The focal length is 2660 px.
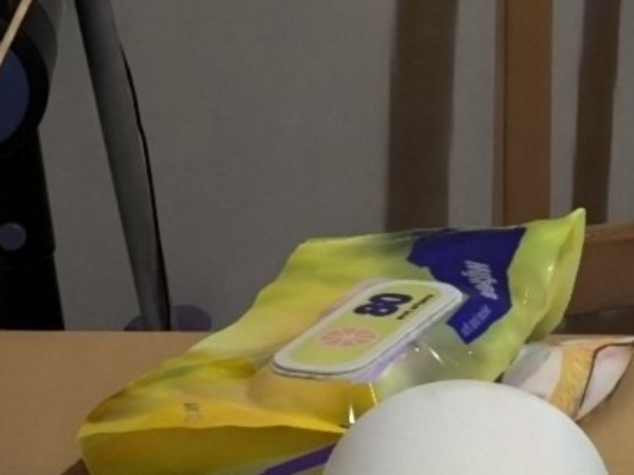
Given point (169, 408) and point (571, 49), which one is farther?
point (571, 49)

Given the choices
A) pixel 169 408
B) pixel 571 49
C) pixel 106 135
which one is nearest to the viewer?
pixel 169 408

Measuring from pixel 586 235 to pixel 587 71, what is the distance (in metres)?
0.16

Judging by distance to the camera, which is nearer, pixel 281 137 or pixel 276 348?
pixel 276 348

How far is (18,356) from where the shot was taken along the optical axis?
115.6cm

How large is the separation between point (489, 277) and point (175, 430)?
0.18 metres

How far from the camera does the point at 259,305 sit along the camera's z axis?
1.12m

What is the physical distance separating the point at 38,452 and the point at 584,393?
0.23 metres

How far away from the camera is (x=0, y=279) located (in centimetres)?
177.0

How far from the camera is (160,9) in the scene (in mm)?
1844

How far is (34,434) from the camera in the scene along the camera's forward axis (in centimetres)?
109.3

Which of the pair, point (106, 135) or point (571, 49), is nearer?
point (106, 135)

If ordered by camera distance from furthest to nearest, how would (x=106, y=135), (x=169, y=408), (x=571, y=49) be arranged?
1. (x=571, y=49)
2. (x=106, y=135)
3. (x=169, y=408)

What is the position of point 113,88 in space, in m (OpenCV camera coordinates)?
(-0.129, -0.095, 1.704)

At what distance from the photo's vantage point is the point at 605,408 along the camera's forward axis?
1.12m

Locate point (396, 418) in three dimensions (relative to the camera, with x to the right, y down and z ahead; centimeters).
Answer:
(2.7, 6.1, 90.1)

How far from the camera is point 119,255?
1.91 m

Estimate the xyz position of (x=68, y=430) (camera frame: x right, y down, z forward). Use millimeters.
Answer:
(-102, 79, 1096)

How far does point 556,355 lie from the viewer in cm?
109.7

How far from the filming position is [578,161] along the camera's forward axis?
1887 millimetres

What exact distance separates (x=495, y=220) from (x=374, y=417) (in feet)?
2.80

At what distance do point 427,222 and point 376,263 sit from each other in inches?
30.64

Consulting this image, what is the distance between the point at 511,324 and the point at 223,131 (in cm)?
81.6
